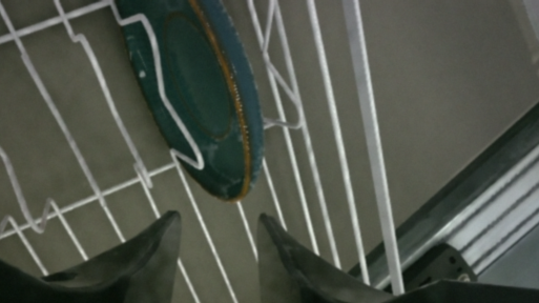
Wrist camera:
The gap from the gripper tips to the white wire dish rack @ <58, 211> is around 6.2 inches.
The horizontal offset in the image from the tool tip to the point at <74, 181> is 4.5 inches left.
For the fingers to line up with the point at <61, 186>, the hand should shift 4.8 inches left.
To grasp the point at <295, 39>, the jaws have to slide right.
